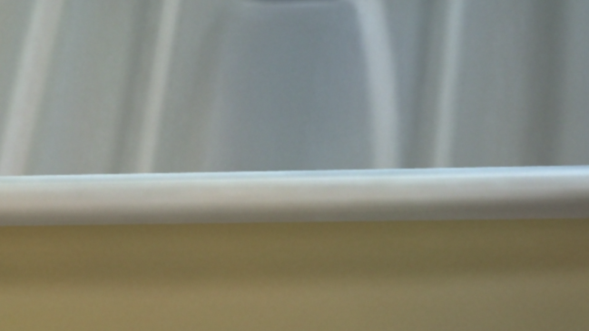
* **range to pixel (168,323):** 45.1 centimetres.
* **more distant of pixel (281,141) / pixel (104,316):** Pixel (281,141).
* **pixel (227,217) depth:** 43.3 centimetres.
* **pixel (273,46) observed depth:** 59.2 centimetres.
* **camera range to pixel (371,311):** 44.1 centimetres.
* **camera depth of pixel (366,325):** 44.3 centimetres.
